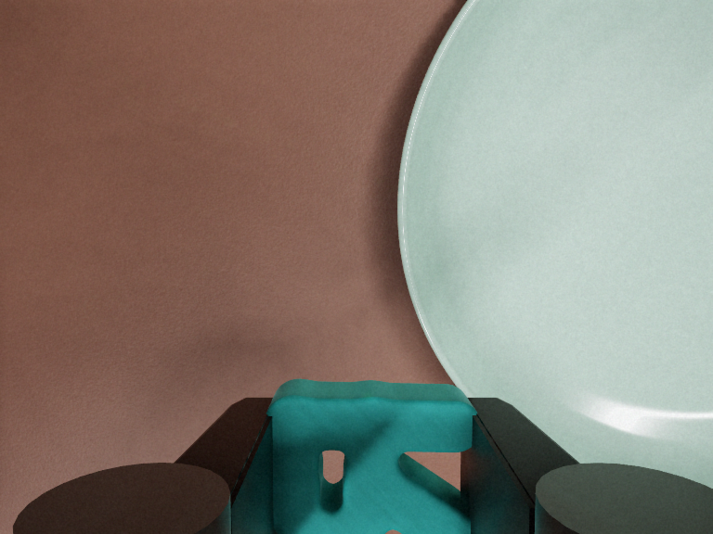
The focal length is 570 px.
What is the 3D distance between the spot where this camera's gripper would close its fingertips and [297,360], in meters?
0.136

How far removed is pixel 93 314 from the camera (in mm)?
241

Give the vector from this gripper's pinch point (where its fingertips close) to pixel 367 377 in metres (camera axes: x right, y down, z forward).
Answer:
(0.002, 0.011, 0.129)

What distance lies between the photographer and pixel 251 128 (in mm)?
209

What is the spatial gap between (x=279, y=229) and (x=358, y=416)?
0.139m

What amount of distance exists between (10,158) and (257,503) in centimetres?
21.6

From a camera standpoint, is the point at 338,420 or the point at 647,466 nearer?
the point at 338,420

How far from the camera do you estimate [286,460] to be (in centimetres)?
8.6

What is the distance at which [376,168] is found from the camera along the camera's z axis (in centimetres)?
20.5

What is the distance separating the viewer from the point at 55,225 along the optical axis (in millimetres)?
234

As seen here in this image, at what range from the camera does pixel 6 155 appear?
230 millimetres

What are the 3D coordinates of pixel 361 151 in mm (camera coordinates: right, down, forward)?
(2, -41, 204)

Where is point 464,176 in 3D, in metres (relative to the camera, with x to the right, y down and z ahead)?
(0.036, -0.030, 0.190)

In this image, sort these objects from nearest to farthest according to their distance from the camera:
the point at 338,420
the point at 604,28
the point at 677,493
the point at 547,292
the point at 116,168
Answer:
the point at 677,493 → the point at 338,420 → the point at 604,28 → the point at 547,292 → the point at 116,168

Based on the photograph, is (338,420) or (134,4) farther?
(134,4)

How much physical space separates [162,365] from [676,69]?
218mm

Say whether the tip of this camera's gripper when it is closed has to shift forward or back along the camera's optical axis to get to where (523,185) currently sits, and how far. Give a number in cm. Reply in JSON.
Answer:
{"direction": "forward", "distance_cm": 9.6}

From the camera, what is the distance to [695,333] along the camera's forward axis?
194 mm

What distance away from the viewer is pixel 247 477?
66mm

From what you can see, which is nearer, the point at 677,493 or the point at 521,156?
the point at 677,493

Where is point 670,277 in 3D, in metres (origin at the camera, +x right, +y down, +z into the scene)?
(0.106, 0.004, 0.192)

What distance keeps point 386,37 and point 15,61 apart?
0.144 meters

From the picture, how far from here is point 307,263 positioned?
218mm

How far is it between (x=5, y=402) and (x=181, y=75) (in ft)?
0.565

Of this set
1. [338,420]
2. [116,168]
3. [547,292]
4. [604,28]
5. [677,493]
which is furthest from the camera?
[116,168]

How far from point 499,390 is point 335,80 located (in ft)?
0.400

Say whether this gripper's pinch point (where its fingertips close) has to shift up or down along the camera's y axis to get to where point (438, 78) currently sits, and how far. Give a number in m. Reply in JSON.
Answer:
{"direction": "up", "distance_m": 0.088}
